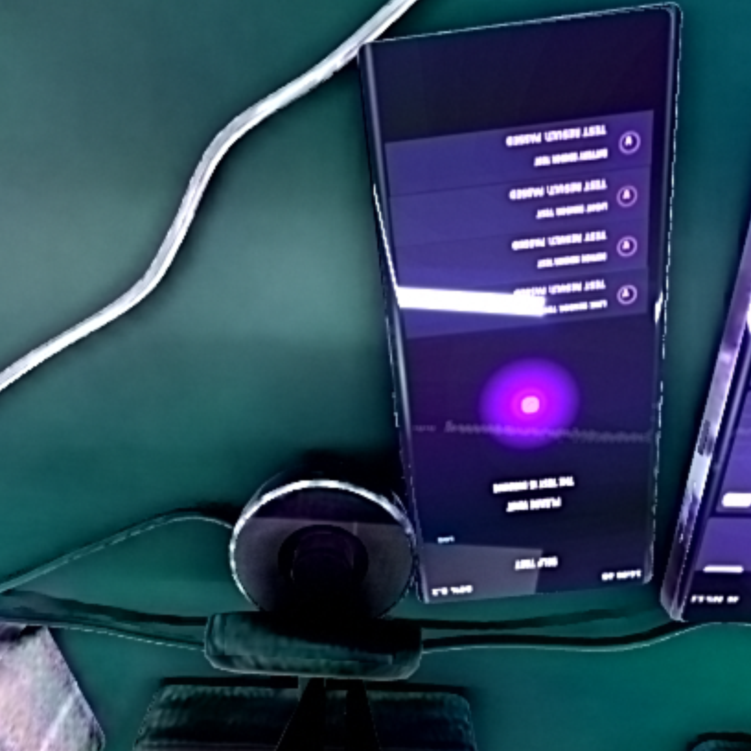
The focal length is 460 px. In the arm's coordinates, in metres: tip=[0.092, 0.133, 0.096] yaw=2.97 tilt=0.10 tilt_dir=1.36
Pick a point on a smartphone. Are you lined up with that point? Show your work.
Smartphone: at (507, 451)
Going straight down, the gripper lands at: (338, 678)
Offset right in the image: about 0.046 m
Offset up in the image: about 0.044 m
Image right, in the arm's axes = (cos(yaw), sin(yaw)) = (cos(2.97), sin(2.97)) = (-0.985, 0.171)
Image up, in the arm's axes = (-sin(yaw), cos(yaw)) = (-0.171, -0.985)
Move = offset right * image right + offset up * image up = 0.046 * (-0.985, 0.171) + 0.044 * (-0.171, -0.985) = (-0.053, -0.035) m
Target = tip + move = (0.092, 0.133) + (-0.053, -0.035) = (0.039, 0.098) m
Length of the move = sqrt((-0.053)^2 + (-0.035)^2) = 0.064 m
Lined up (within 0.02 m)? 0.064 >= 0.02, so no
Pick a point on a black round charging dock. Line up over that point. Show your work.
Black round charging dock: at (291, 554)
Going straight down, the gripper lands at: (338, 678)
Offset right in the image: about -0.015 m
Offset up in the image: about 0.011 m
Image right, in the arm's axes = (cos(yaw), sin(yaw)) = (cos(2.97), sin(2.97)) = (-0.985, 0.171)
Image up, in the arm's axes = (-sin(yaw), cos(yaw)) = (-0.171, -0.985)
Move = offset right * image right + offset up * image up = -0.015 * (-0.985, 0.171) + 0.011 * (-0.171, -0.985) = (0.013, -0.013) m
Target = tip + move = (0.092, 0.133) + (0.013, -0.013) = (0.105, 0.120) m
Length of the move = sqrt(0.013^2 + (-0.013)^2) = 0.018 m
Already lined up (within 0.02 m)? 0.018 < 0.02, so yes
